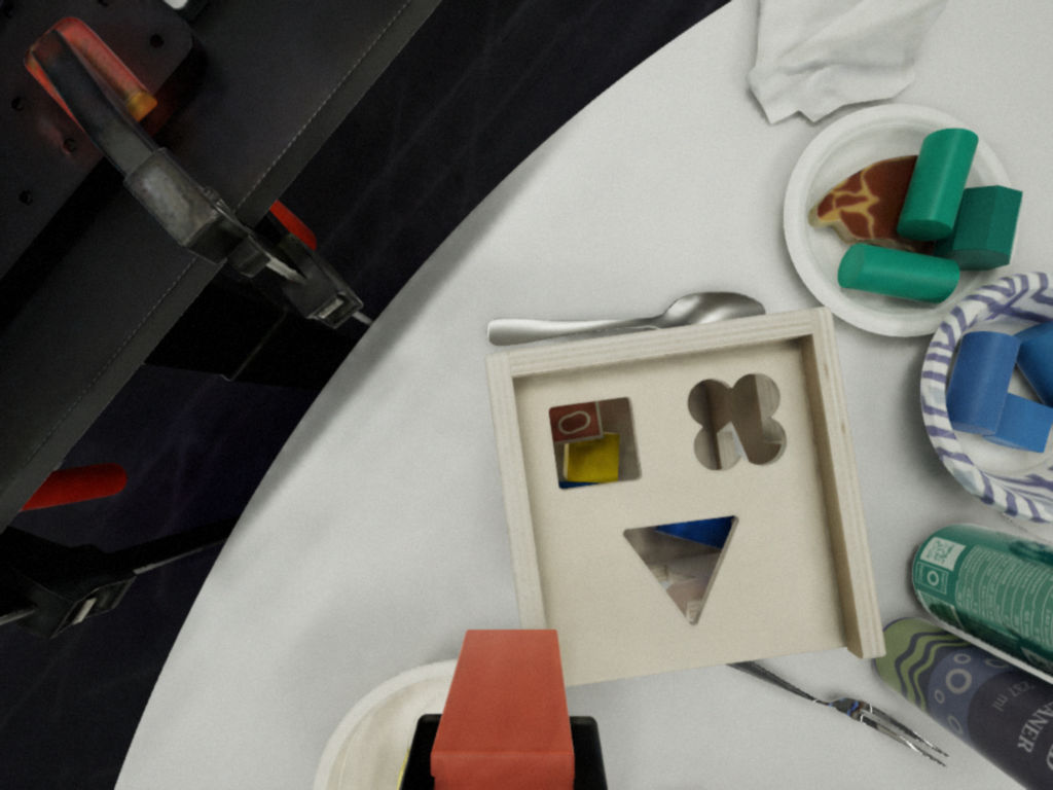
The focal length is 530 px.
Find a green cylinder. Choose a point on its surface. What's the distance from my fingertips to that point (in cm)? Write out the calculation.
Where the fingertips would meet: at (506, 746), depth ≈ 12.4 cm
Green cylinder: at (888, 264), depth ≈ 32.4 cm
Forward = object depth − fingertip depth = 32.4 − 12.4 = 20.0 cm
Right of the fingertips ≈ 22.7 cm
Down from the fingertips ≈ -16.3 cm
Total distance = √(forward² + right² + down²) = √(20.0² + 22.7² + (-16.3)²) = 34.4 cm
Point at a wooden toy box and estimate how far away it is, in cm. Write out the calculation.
Position in the image: (785, 406)
Opposite edges: (507, 529), (858, 480)
Size in pixels = √((858 − 507)² + (529 − 480)²) = 354 px
True size ≈ 13.9 cm
Distance = focal length × true size / size in pixels = 530 × 13.9 / 354 = 20.8 cm
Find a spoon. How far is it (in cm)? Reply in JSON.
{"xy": [498, 329], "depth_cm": 34.8}
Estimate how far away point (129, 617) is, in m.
1.076
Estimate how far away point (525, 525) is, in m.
0.205
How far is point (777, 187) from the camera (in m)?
0.357
